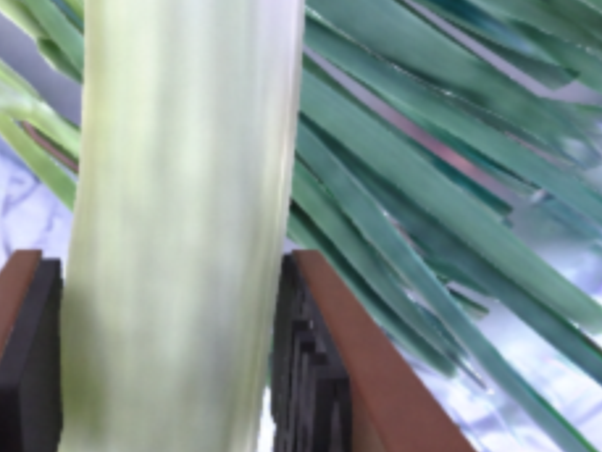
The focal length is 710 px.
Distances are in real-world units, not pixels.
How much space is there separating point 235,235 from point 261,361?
23 millimetres

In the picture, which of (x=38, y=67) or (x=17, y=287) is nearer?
(x=17, y=287)

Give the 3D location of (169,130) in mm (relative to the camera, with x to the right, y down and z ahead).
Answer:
(-16, -11, 83)

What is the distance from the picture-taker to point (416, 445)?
6.6 cm

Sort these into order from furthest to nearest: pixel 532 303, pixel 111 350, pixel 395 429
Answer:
pixel 532 303 → pixel 111 350 → pixel 395 429

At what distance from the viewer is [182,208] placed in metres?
0.087

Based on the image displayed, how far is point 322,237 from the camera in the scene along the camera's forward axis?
0.384m

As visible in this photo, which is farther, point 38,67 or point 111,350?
point 38,67

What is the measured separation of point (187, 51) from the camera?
8.0cm

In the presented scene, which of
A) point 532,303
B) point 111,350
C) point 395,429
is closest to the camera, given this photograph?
point 395,429

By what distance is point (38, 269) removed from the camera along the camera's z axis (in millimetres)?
96

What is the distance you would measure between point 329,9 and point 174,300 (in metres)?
0.242

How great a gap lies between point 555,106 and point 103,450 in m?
0.328

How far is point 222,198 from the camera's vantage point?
0.088 m

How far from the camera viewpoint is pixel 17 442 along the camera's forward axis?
7.1 centimetres

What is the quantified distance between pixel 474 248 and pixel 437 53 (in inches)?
3.81

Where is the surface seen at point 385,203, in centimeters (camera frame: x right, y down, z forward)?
(3.8, -1.1, 35.5)

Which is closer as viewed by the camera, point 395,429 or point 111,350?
point 395,429

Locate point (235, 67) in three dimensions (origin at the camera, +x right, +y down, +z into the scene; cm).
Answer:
(-0.8, -1.8, 8.2)

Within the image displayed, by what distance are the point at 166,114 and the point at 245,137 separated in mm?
10

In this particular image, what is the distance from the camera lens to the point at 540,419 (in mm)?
384

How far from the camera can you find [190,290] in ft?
0.300
